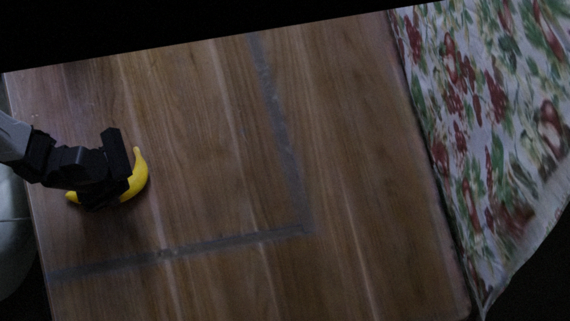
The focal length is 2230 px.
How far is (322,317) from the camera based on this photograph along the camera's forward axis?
3.987 meters

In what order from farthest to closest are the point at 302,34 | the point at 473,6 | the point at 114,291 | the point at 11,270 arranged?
the point at 11,270 > the point at 302,34 > the point at 114,291 > the point at 473,6

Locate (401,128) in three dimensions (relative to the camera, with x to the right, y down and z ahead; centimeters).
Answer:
(21.7, -6.0, 416.2)

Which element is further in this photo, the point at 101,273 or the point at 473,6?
the point at 101,273

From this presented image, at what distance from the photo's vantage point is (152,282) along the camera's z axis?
156.83 inches

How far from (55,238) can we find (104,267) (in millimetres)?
103

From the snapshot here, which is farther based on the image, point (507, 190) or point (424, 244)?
point (424, 244)

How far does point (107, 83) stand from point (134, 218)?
0.906ft

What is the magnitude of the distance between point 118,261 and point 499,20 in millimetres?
854

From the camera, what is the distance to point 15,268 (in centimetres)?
466.1

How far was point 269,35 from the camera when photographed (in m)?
4.217

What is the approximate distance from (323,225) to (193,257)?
24.5 centimetres

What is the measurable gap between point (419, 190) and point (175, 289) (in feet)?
1.617

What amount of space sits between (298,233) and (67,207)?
1.376 feet

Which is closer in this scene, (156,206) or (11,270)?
(156,206)

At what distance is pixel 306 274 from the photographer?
401.9 centimetres

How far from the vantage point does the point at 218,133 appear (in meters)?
4.121

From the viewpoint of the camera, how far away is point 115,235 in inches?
158.07

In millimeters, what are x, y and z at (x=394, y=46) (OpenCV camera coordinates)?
(208, -217, 4234)

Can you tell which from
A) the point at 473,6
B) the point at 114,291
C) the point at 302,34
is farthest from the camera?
the point at 302,34

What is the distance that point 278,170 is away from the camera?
4.101m

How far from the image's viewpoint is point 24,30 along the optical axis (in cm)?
237.5

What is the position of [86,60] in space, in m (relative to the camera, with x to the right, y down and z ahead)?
(-0.369, -0.186, 4.158)
